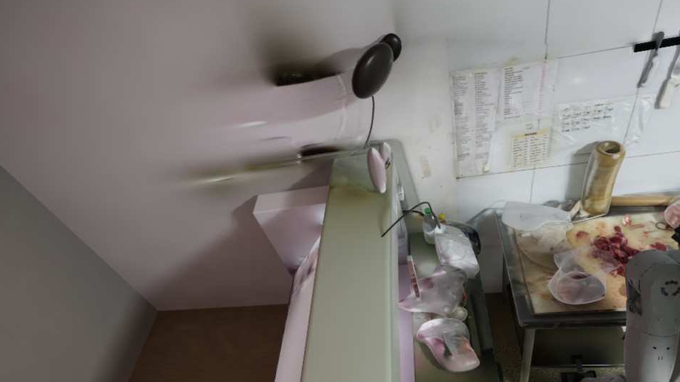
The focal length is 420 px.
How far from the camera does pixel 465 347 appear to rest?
176.5 centimetres

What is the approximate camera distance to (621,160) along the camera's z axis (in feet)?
5.876

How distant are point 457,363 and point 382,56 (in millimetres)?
1268

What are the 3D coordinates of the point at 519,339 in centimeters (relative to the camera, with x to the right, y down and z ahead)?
(102.1, 83.4, 234.0)

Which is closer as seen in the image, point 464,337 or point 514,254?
point 464,337

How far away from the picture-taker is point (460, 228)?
2180 millimetres

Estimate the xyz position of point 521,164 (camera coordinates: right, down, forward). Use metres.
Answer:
(0.884, -0.127, 2.015)

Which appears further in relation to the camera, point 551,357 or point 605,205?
point 551,357

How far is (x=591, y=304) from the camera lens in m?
1.723

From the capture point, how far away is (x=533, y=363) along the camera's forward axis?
2.235 meters

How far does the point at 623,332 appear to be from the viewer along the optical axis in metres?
1.761

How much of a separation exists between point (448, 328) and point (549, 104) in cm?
105.7

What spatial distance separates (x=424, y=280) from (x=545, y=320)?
1.743 feet

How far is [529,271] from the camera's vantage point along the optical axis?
1.900 meters

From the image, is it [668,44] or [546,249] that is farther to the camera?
[546,249]

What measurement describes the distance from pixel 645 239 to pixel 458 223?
2.658 feet

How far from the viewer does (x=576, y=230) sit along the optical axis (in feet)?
6.515
